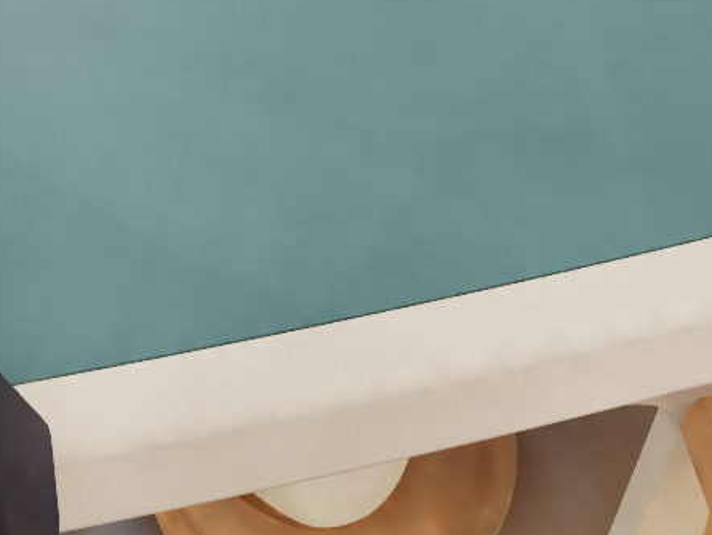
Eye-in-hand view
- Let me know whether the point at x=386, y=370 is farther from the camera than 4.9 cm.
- Yes
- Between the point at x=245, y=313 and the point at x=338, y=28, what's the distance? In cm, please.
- ~5.9 cm
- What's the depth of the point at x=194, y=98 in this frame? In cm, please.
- ~14.7 cm
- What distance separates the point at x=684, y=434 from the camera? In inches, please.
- ~5.9 in
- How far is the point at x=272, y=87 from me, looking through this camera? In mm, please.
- ~148 mm
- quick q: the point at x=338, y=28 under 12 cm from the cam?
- No
